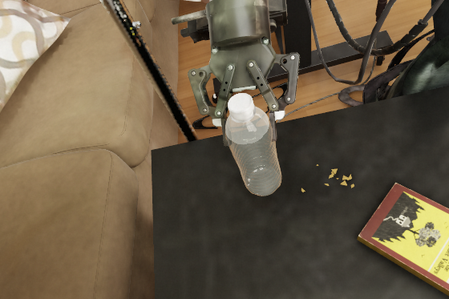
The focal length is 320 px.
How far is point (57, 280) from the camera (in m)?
0.574
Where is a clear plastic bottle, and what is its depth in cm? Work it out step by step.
Pixel: (262, 158)
Endpoints: (234, 159), (275, 146)
Size in the image = √((275 - 234)² + (159 - 146)²) = 43 px
Real size ≈ 5.8 cm
Depth = focal length × real size / size in the image = 320 × 5.8 / 43 = 43.2 cm
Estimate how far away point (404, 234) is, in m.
0.455
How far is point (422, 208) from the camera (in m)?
0.465
